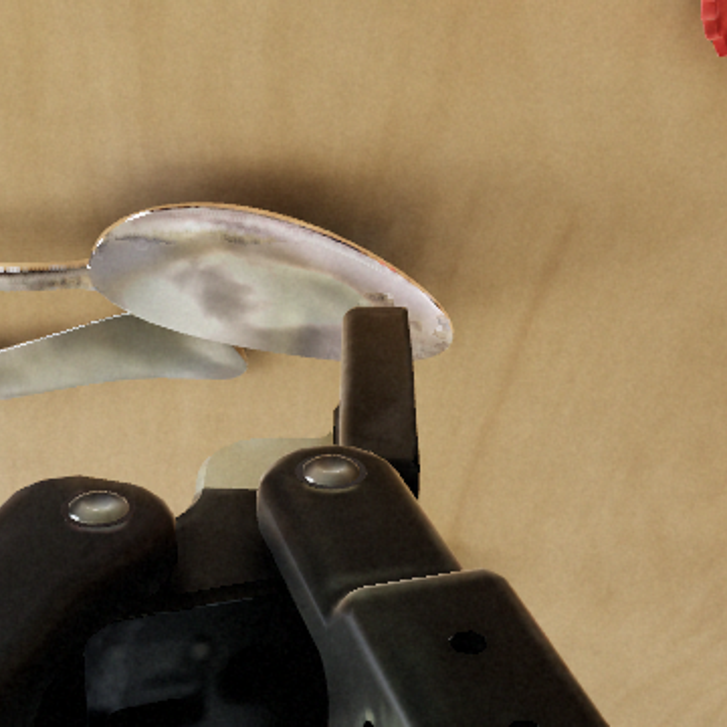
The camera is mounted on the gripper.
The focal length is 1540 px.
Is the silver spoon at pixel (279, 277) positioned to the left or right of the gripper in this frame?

Left

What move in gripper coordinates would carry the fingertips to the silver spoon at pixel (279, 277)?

4.1cm left, then 3.4cm down, then 11.2cm forward

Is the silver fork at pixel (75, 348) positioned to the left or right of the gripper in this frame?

Left

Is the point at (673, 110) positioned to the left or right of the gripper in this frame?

Right

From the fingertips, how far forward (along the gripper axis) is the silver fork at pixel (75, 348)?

13.7cm

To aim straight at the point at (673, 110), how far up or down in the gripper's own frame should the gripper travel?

0.8cm up

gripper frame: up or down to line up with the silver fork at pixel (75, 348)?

Down

